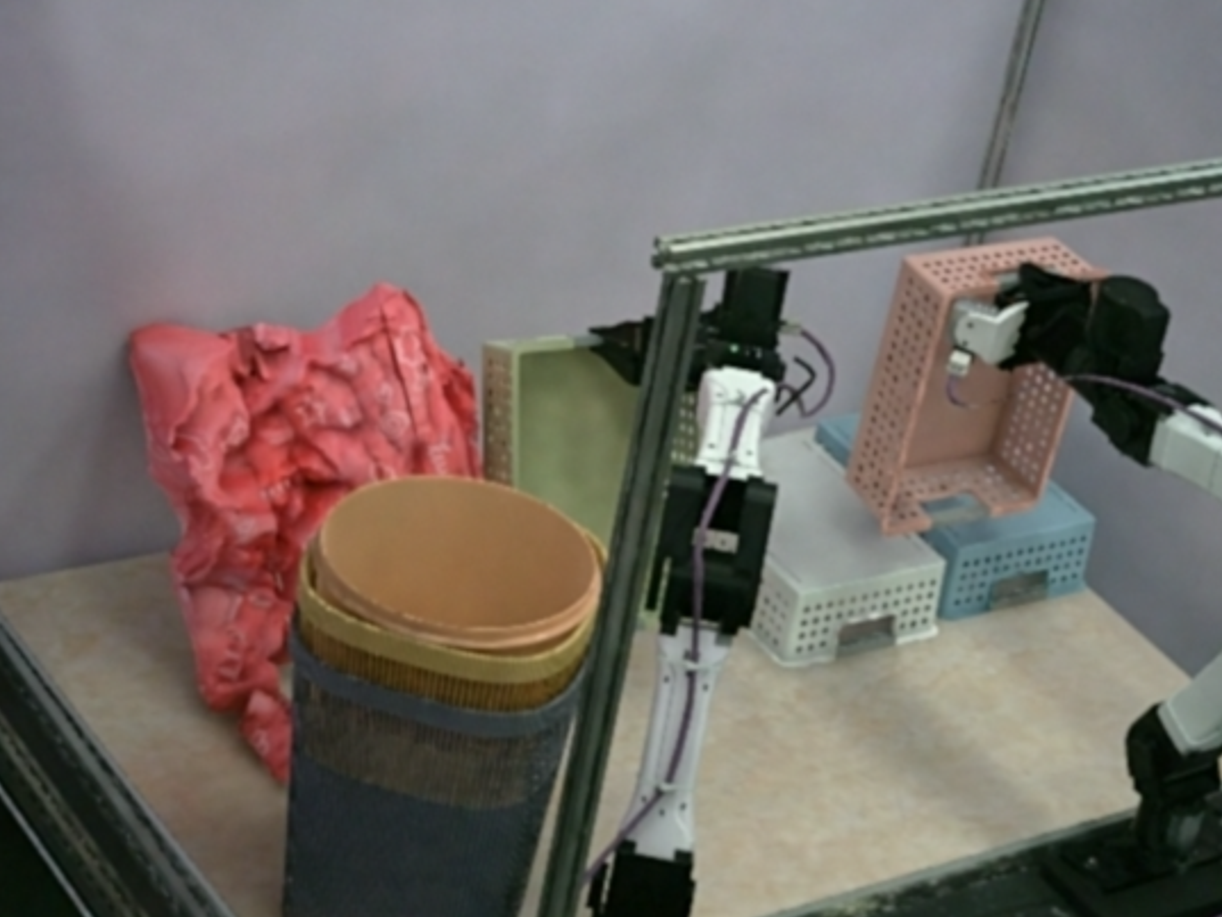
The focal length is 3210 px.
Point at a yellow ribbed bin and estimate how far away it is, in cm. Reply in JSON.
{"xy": [460, 665], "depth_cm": 254.5}
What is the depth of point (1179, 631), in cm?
348.1
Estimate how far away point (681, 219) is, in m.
3.393
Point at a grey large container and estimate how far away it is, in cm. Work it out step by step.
Pixel: (410, 915)
Edges: (289, 779), (545, 817)
Apparent size = √((545 - 289)² + (817 - 779)²) = 259 px
Real size ≈ 21.8 cm
Depth = focal length · real size / apparent size = 3210 · 21.8 / 259 = 270.2 cm
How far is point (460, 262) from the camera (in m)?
3.253
